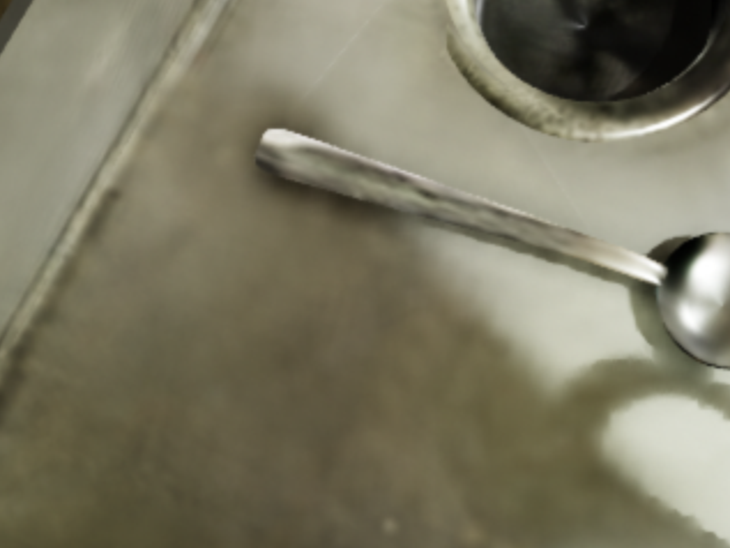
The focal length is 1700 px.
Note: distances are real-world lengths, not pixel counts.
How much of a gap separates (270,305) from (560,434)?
93 mm

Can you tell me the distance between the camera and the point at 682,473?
19.56 inches

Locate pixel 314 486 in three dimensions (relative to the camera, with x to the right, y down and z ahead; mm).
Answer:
(-15, 61, 491)

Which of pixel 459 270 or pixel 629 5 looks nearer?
pixel 459 270

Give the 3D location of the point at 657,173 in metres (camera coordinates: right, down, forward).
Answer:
(0.090, -0.031, 0.528)

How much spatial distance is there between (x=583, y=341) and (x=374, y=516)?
82 millimetres

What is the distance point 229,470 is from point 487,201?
0.111m

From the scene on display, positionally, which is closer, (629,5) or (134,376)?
(134,376)

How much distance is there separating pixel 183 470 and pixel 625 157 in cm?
16.7

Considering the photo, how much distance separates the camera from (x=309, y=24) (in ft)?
1.770

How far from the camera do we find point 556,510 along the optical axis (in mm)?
492

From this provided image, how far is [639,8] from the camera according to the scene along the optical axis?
578 millimetres

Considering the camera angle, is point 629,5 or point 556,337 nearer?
point 556,337

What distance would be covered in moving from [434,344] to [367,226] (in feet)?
0.138

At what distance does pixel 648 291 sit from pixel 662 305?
13 mm

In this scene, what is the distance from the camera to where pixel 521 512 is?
49.1cm

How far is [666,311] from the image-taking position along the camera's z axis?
1.653 ft

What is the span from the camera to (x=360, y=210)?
520 mm

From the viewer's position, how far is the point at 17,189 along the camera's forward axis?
0.450 meters

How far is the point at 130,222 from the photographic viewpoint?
514 millimetres

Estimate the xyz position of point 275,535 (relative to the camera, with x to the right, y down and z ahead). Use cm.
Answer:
(-2.6, 7.4, 48.6)
